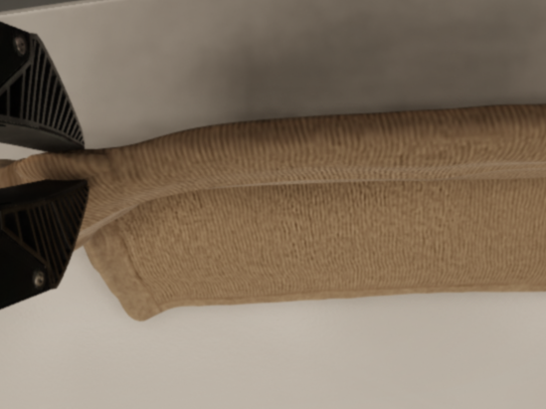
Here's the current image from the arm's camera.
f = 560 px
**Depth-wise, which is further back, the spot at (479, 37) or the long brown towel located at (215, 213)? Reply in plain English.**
Seen from the camera, of the spot at (479, 37) and the long brown towel located at (215, 213) the further one is the long brown towel located at (215, 213).

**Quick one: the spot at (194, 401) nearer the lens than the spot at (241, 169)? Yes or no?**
No.

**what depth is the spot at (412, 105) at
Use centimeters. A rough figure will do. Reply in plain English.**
The camera is separated from the spot at (412, 105) by 26 cm.

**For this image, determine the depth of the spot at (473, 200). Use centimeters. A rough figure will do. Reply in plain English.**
Along the camera's viewing axis, the spot at (473, 200) is 28 cm out.

